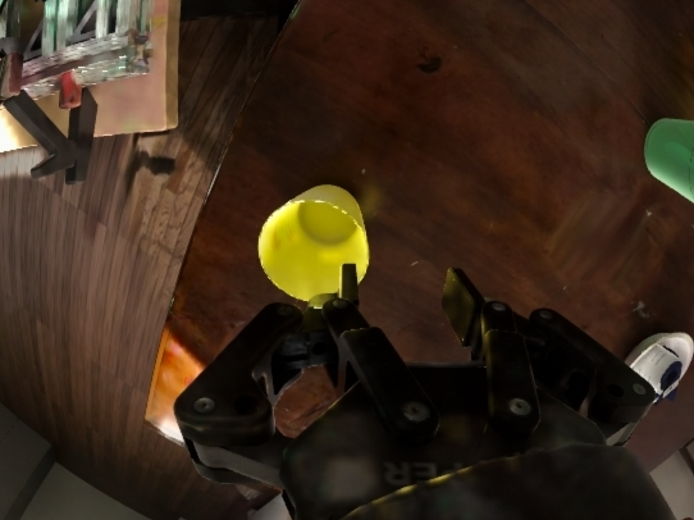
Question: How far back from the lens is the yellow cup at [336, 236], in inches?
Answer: About 12.8 inches.

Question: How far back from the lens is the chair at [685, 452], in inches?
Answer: About 26.0 inches.

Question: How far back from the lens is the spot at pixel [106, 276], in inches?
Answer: About 51.4 inches.

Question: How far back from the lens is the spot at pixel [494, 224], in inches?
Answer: About 12.1 inches.

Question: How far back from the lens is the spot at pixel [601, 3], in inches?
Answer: About 8.0 inches.

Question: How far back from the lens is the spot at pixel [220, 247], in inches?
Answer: About 13.5 inches.

